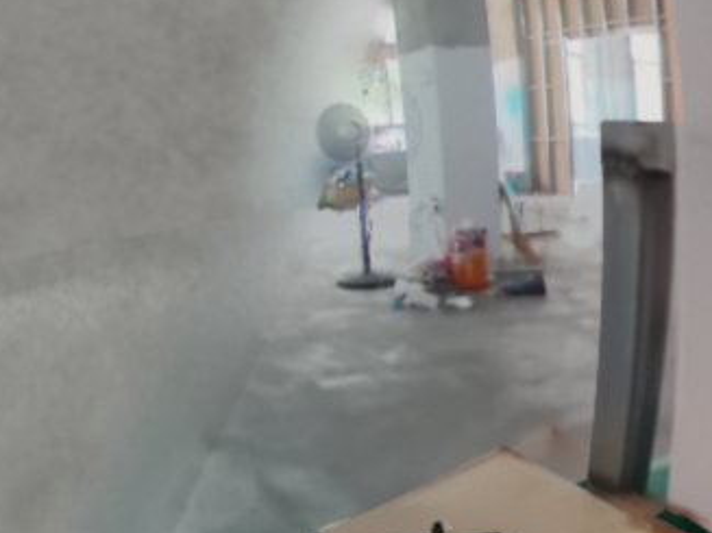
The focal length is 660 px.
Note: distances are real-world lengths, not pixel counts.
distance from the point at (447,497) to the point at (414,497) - 26 mm
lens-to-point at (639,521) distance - 430 mm
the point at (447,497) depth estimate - 487 mm
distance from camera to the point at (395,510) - 474 mm
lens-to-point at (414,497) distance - 490 mm
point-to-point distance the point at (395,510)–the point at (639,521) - 186 mm
